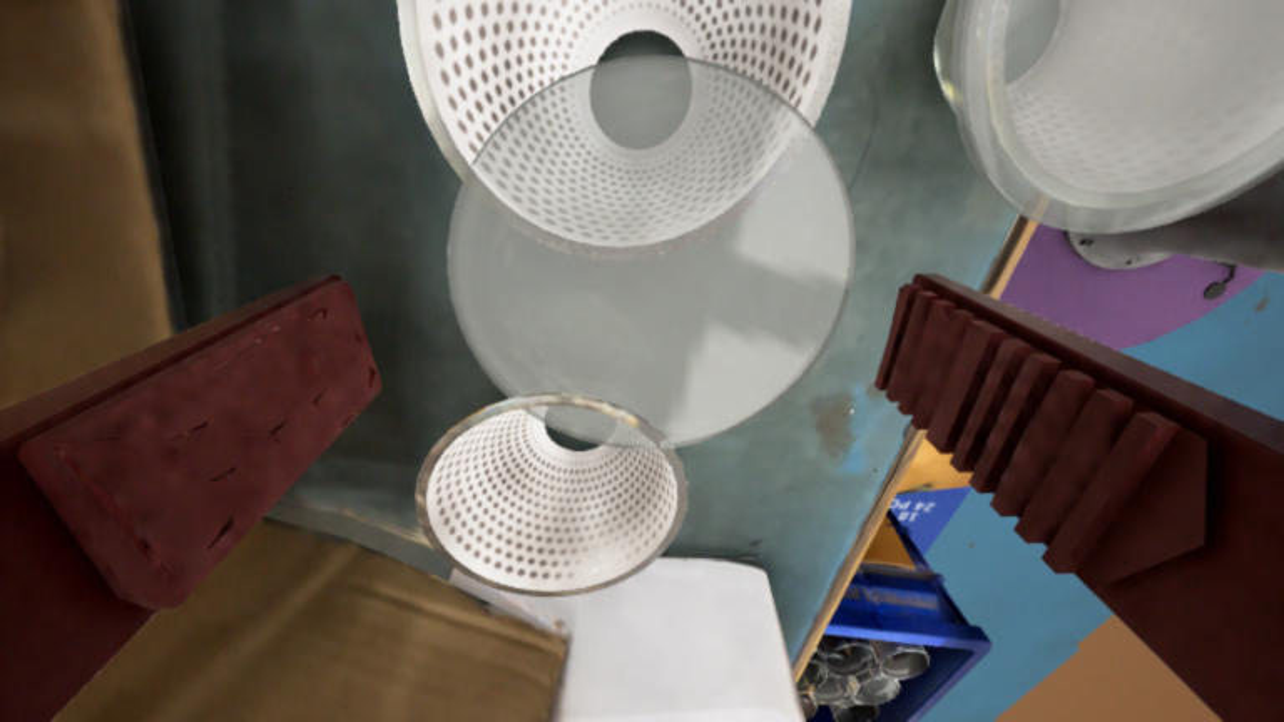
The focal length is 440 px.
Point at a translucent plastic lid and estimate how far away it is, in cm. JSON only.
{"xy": [569, 278], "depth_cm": 9.2}
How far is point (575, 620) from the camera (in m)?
0.181
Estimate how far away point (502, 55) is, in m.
0.091
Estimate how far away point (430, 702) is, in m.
0.137
